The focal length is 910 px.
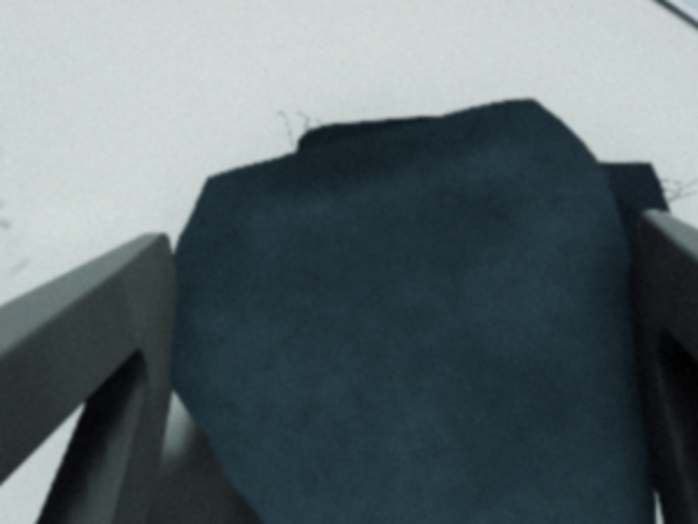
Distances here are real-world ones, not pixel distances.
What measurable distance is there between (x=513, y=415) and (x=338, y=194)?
35 mm

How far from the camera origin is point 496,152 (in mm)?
116

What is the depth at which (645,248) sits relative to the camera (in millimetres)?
100

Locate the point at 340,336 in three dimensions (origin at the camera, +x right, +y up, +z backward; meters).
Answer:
(-0.001, -0.009, -0.108)

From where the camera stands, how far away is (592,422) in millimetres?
102

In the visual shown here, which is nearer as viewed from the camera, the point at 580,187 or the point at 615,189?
the point at 580,187

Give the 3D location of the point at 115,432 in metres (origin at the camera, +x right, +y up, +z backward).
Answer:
(-0.024, -0.017, -0.099)

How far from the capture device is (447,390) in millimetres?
104

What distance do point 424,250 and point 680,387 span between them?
0.111 feet

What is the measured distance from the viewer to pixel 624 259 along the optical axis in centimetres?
11.0

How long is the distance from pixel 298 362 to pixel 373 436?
12 mm

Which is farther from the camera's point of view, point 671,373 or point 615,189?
point 615,189

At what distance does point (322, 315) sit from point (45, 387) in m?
0.04

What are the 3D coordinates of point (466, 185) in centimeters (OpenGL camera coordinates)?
(1.5, 1.0, -11.4)

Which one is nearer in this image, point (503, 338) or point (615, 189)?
point (503, 338)

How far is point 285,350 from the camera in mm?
108

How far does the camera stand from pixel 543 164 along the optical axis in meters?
0.12

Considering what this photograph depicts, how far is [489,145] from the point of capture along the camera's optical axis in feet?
0.38

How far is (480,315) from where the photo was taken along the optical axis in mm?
107

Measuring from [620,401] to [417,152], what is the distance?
1.56 inches

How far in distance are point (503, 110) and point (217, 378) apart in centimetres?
5.0
